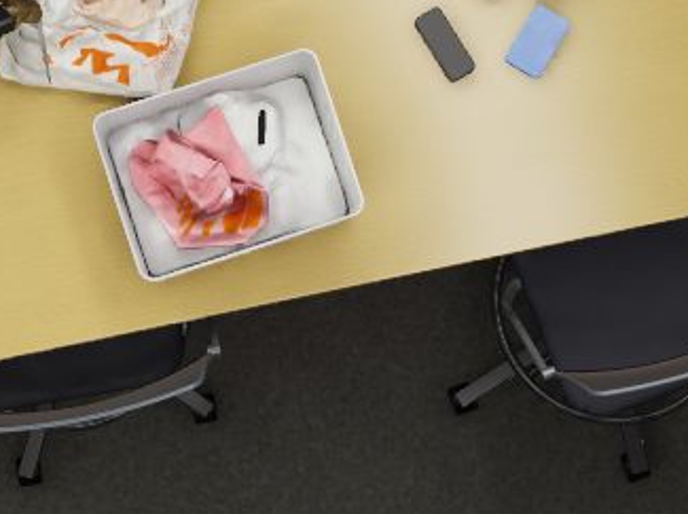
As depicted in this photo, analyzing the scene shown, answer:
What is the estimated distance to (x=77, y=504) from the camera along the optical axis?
17.827 feet

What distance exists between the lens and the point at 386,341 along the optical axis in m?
5.497

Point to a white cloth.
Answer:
(308,193)

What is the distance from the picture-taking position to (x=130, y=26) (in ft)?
14.652

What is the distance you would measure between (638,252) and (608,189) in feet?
0.894

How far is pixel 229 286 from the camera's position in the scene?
14.713 ft

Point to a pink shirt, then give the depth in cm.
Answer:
(191, 195), 440.8 cm

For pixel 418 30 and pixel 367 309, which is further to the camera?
pixel 367 309

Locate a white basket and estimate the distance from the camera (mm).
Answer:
[248,79], 4436 mm

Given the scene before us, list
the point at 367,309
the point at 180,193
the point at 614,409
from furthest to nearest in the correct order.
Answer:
the point at 367,309 → the point at 614,409 → the point at 180,193

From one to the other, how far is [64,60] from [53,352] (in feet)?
1.858

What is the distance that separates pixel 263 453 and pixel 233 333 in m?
0.253

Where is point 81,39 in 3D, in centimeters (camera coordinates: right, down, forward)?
(-43.5, -36.1, 442.8)

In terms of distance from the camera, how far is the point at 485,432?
5486mm

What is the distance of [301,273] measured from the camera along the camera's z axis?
4492 millimetres

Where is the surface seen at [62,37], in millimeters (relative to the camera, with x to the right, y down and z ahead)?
(-465, -364, 4418)

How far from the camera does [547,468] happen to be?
5.484 meters

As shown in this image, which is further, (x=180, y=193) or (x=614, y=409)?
(x=614, y=409)

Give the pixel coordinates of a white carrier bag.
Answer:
(121, 70)

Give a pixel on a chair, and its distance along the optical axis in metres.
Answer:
(680, 301), 4.765 metres

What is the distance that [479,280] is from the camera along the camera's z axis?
551.9cm

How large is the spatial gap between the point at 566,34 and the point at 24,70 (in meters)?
0.918
